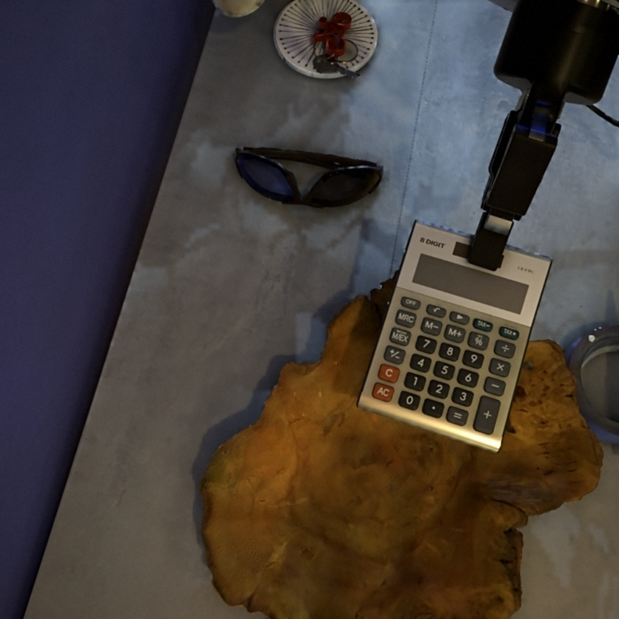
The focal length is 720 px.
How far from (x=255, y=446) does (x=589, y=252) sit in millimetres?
347

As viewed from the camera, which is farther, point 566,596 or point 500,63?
point 566,596

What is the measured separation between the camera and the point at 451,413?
1.606 ft

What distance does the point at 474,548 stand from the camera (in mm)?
522

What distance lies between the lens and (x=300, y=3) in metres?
0.734

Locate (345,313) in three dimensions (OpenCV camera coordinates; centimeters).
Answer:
(2.8, 0.3, 56.9)

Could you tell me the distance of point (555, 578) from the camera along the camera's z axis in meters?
0.546

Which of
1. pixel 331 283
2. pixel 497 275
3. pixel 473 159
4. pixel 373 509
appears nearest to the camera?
pixel 497 275

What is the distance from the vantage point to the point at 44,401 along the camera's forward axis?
532mm

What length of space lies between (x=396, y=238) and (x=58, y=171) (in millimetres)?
297

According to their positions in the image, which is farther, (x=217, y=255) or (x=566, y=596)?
(x=217, y=255)

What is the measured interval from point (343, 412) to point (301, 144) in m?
0.265

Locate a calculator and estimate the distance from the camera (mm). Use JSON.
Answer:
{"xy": [437, 303], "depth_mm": 513}

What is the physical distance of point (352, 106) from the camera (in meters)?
0.699

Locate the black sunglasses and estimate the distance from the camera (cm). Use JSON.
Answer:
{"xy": [280, 180], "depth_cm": 63.5}

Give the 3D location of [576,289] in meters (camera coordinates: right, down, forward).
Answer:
(0.235, -0.017, 0.633)

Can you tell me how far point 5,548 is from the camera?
505 millimetres

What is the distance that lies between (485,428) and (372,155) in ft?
0.997

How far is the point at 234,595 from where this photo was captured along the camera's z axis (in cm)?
49.4
